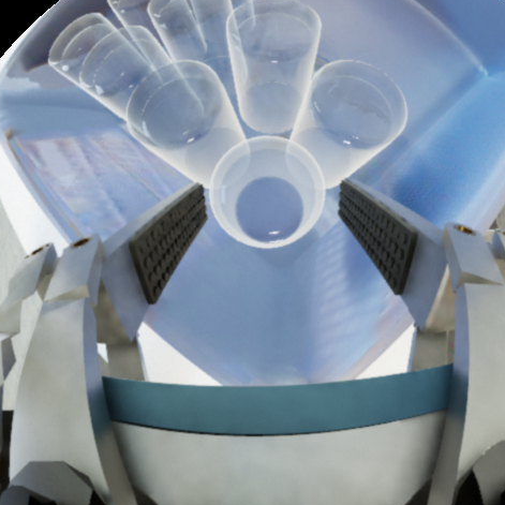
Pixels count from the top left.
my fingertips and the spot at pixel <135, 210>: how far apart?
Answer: 8.6 centimeters
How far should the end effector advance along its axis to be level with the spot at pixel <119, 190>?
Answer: 1.8 centimeters
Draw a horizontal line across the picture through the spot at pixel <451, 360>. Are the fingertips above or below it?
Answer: Above
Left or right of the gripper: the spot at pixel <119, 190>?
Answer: Left
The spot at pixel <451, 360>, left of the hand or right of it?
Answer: Right
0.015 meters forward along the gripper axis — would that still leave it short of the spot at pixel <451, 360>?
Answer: Yes
